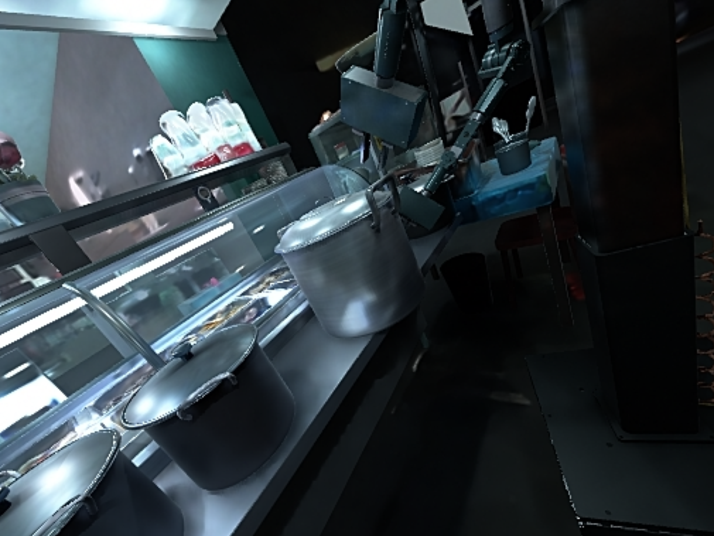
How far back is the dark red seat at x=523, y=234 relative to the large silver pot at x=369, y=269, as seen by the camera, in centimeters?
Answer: 99.8
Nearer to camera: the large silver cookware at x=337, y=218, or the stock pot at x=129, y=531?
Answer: stock pot
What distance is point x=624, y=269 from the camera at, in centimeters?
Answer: 62.0
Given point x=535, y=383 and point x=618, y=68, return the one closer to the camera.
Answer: point x=618, y=68
